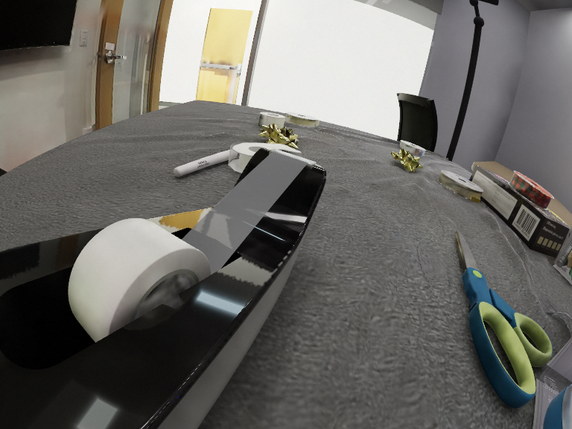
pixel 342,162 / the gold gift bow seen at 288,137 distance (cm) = 9
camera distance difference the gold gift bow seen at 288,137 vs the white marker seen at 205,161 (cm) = 14
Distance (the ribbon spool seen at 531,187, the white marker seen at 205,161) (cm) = 50
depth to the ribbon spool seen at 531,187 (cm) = 29
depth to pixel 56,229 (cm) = 13
